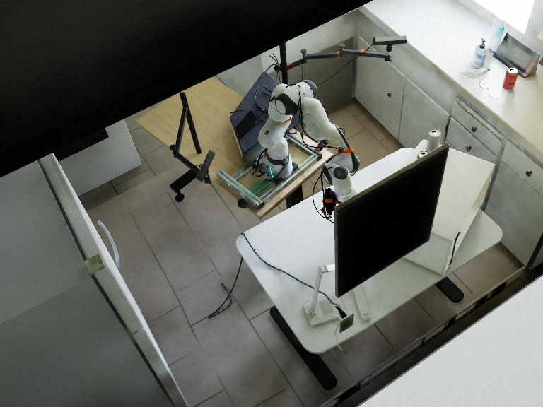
Please tell me the depth of point column 243, row 127 as seen from the camera. [centimeters] Tell me briefly.
Answer: Somewhere near 338 centimeters.
Tell me how much more distant the white bottle at column 498, row 26 is than the white power strip at column 363, row 311. [centimeters] Tell me briefly.
Answer: 63 centimeters farther.
Give the depth of the red soda can at column 511, row 78 relative to the camera. [centimeters] Tell me briefly.
Answer: Roughly 318 centimeters from the viewpoint.
I need to know: is the white desk lamp at column 312, row 309 over 400 centimeters from the camera? Yes or no?
Answer: No
what's the real distance the soap bottle at column 480, row 47 to the white desk lamp at column 312, row 309
[centimeters] Tell me briefly.
Answer: approx 183 centimeters
